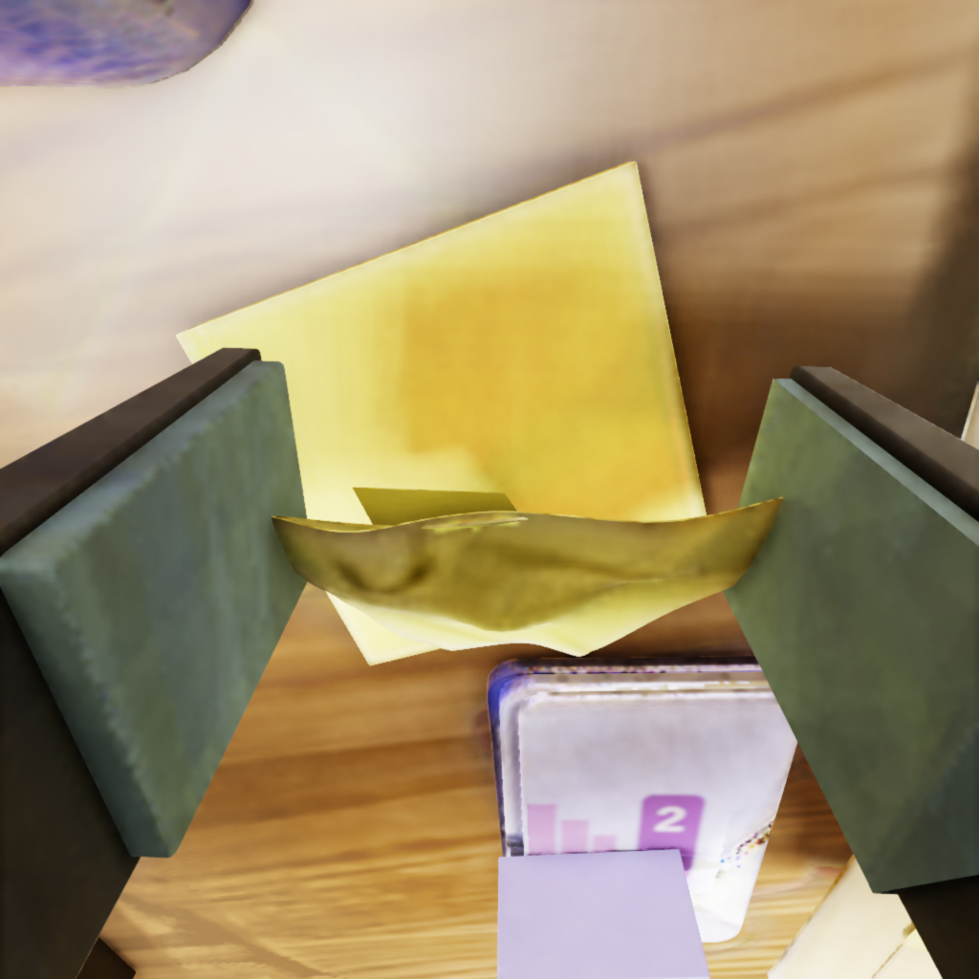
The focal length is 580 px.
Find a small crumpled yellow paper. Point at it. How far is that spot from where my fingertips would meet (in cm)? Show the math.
Where the fingertips would meet: pixel (518, 480), depth ≈ 7.1 cm
Small crumpled yellow paper: pixel (434, 581), depth ≈ 6.5 cm
Ahead = object depth − fingertip depth = 6.5 − 7.1 = -0.6 cm
Right of the fingertips ≈ -1.0 cm
Down from the fingertips ≈ 1.1 cm
Total distance = √(ahead² + right² + down²) = √((-0.6)² + (-1.0)² + 1.1²) = 1.6 cm
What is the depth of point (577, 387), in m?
0.097
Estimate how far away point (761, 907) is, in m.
0.183
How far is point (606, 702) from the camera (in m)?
0.123
